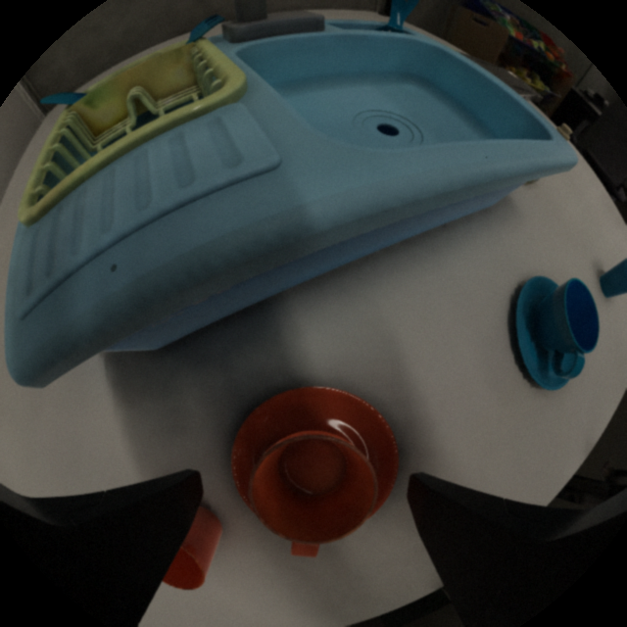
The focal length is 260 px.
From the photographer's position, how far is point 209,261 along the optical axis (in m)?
0.06

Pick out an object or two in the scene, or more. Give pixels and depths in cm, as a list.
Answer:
- blue mug (576,311): 14.0 cm
- blue toy sink (154,198): 6.5 cm
- orange cup (303,478): 13.1 cm
- yellow green dish rack (166,87): 13.8 cm

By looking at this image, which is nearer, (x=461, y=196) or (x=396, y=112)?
(x=461, y=196)

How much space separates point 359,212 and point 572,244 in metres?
0.32

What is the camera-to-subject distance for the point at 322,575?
0.379ft

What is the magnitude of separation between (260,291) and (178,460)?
12.6 cm

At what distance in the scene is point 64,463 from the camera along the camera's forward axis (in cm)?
12.5

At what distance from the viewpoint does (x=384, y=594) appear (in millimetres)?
108

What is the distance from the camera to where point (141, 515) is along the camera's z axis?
0.04 meters

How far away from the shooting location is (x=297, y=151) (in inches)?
2.89

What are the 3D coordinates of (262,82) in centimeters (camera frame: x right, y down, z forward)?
(-2.5, -11.3, 8.9)

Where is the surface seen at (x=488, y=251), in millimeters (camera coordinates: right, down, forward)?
(147, -52, 179)

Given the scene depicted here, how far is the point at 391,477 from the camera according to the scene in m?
0.13

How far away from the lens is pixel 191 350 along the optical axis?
0.511ft

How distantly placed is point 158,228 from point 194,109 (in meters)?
0.06

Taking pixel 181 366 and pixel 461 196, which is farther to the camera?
pixel 181 366

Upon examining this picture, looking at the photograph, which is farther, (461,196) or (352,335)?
(352,335)

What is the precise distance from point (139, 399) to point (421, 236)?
0.24m
